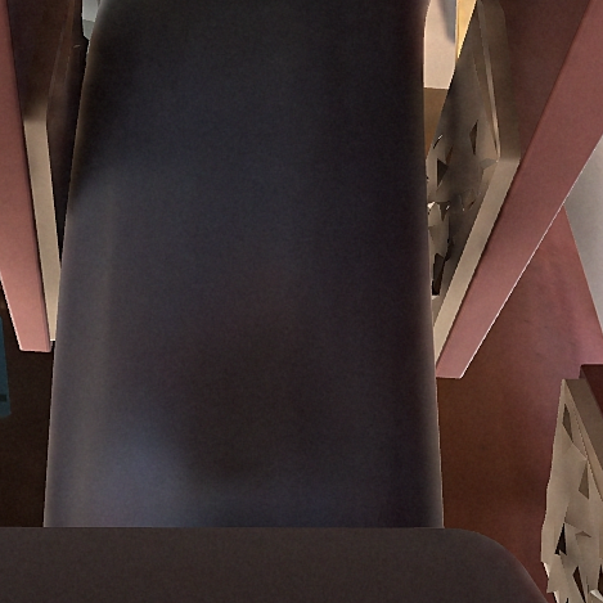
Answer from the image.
### What's the as-the-crow-flies distance from point <143, 25> to point <415, 264>?
A. 2 centimetres
B. 4 centimetres
C. 7 centimetres
D. 15 centimetres
B

### Tell me how far into the scene point <588, 441> sits, measured from the camera.
A. 10 centimetres
B. 17 centimetres
A

### Guess how far point <396, 394> is from the lens.
A. 10 centimetres
B. 2 centimetres
C. 5 centimetres
D. 21 centimetres
A

### How far does the camera sit from point <584, 203>?
A. 199 centimetres
B. 54 centimetres
C. 83 centimetres
D. 129 centimetres
B

### Tell me the distance between the camera and point <124, 152>.
A. 3 centimetres
B. 5 centimetres
C. 10 centimetres
C

### How far back from the lens is point <143, 25>?
A. 38 centimetres
B. 21 centimetres
C. 11 centimetres
C

### Range to point <415, 264>?
A. 17 centimetres
B. 10 centimetres
C. 45 centimetres
D. 28 centimetres
B

### Depth to point <319, 505>, please.
A. 9 centimetres
B. 14 centimetres
A

